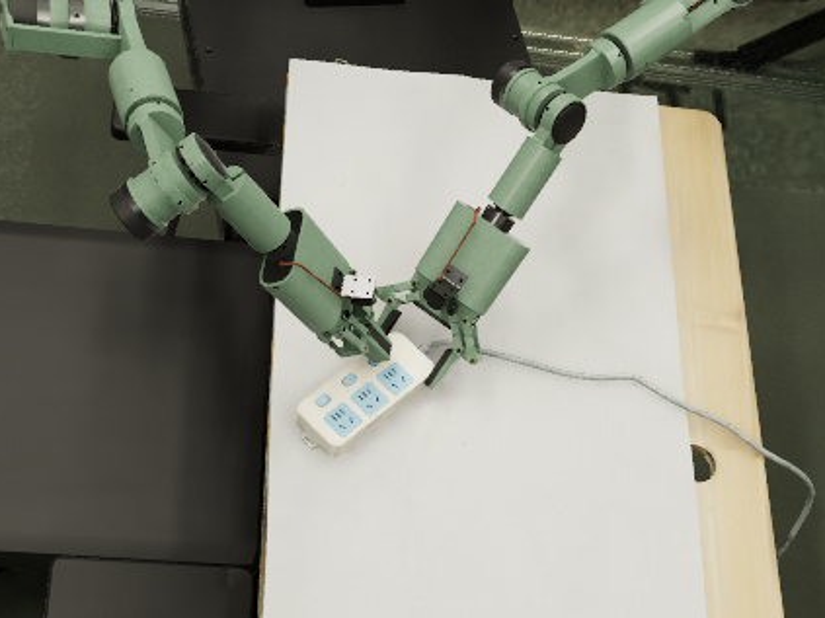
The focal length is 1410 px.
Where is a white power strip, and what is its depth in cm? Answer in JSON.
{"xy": [363, 385], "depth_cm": 160.2}
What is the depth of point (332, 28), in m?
2.241
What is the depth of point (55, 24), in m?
1.496
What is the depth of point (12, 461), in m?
1.735
